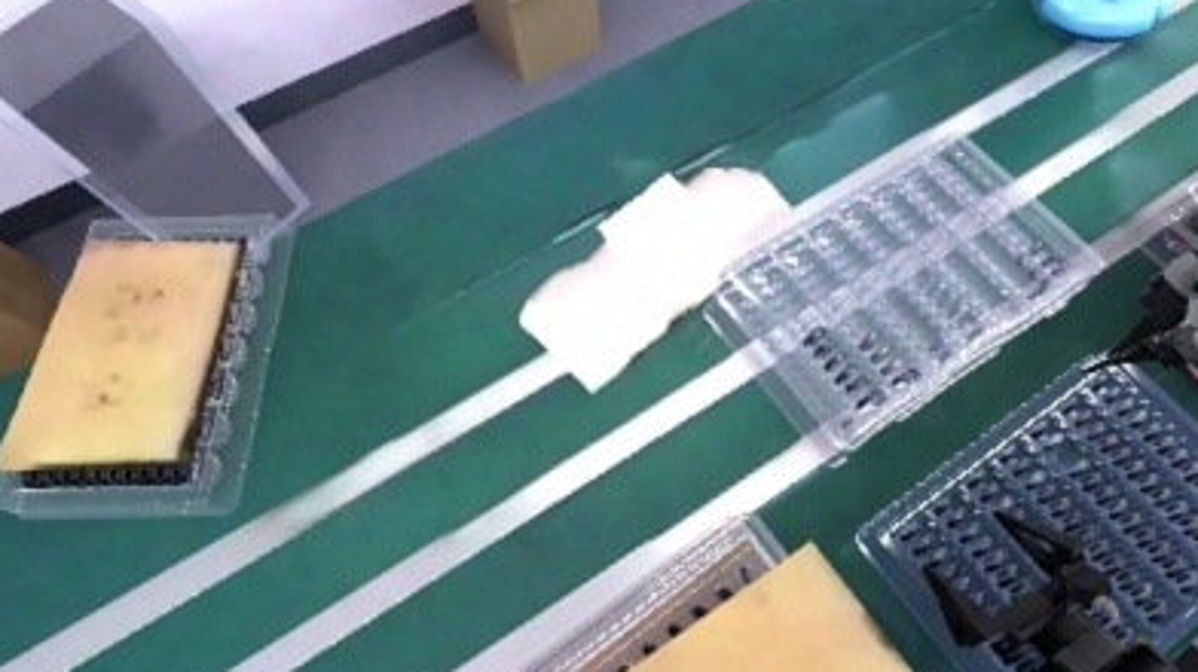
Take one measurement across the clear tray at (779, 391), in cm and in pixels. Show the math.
True span ≈ 27.4 cm
Edges: (706, 303), (840, 463)
Apparent span = √((840 − 706)² + (463 − 303)²) = 209 px
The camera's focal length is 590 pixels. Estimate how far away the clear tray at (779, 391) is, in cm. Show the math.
Depth = focal length × true span ÷ apparent span = 590 × 27.4 ÷ 209 = 77.3 cm
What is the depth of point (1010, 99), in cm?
96.0
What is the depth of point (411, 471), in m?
0.761
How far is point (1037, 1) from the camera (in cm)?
101.6
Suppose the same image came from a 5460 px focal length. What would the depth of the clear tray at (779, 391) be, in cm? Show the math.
Depth = focal length × true span ÷ apparent span = 5460 × 27.4 ÷ 209 = 715.8 cm
